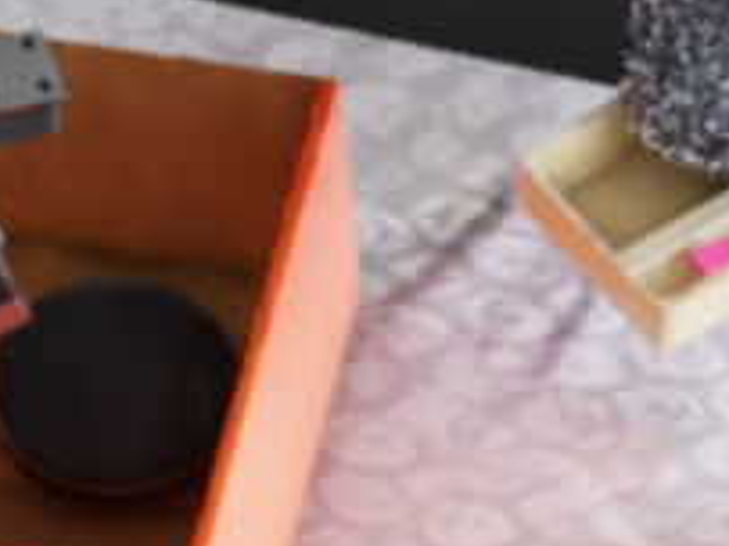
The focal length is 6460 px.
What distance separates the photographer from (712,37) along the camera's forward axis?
184.4cm

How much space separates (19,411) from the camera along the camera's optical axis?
77.24 inches

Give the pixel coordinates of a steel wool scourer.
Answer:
(691,105)

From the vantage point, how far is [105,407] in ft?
6.422

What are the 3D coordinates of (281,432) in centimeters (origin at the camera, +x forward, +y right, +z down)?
(192.7, -2.5, 4.8)

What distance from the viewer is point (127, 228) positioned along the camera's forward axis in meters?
2.022

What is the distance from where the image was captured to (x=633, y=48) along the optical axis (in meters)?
1.857

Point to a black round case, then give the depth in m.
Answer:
(120, 393), 1.960 m

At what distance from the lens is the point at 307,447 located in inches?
77.57

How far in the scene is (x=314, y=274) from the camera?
1.943 meters

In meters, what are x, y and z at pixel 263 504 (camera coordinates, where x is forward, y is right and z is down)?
(1.915, -0.030, 0.069)

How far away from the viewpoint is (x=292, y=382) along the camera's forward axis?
1.933m
